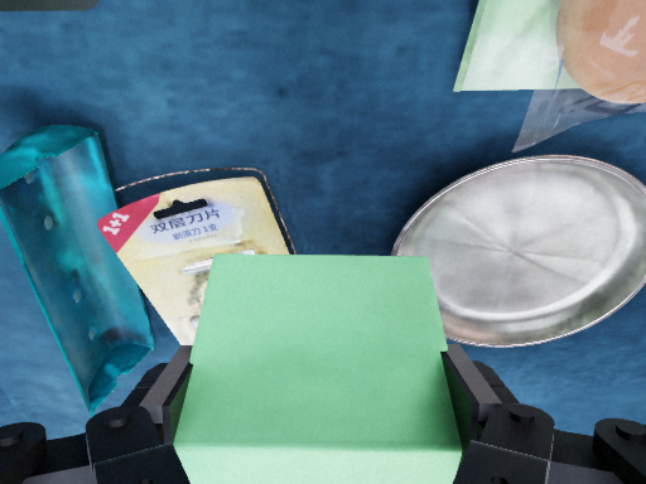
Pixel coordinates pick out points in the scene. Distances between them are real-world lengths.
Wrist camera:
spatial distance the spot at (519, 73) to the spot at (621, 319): 7.3 inches
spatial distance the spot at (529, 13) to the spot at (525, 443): 6.8 inches
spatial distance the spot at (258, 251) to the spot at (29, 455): 7.8 inches
